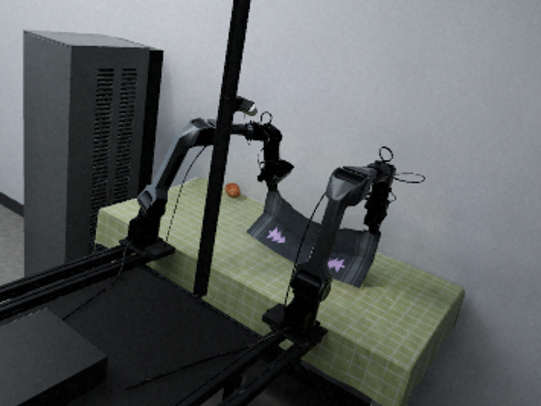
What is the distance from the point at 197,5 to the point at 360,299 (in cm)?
140.1

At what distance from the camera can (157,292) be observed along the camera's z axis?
4.782 ft

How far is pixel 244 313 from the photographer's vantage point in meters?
1.562

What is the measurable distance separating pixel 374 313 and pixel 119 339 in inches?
28.90

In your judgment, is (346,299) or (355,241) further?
(355,241)

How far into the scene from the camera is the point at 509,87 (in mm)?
1532

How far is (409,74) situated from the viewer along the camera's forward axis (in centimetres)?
169.4

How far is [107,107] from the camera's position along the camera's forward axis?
2126 mm

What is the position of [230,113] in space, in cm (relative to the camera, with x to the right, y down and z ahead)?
(-10.1, -22.9, 128.1)

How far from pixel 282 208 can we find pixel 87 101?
3.010ft

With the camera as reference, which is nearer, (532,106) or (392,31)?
(532,106)

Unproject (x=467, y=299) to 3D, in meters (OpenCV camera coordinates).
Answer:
(0.702, 0.345, 1.766)

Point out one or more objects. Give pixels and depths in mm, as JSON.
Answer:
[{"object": "green checked tablecloth", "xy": [404, 301], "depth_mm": 1606}]

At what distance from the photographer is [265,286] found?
61.00 inches

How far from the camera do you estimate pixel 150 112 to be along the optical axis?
7.687 ft

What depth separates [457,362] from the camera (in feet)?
6.038

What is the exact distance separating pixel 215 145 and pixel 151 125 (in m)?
1.173

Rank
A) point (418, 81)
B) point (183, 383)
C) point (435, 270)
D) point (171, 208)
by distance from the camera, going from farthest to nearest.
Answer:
point (171, 208)
point (435, 270)
point (418, 81)
point (183, 383)
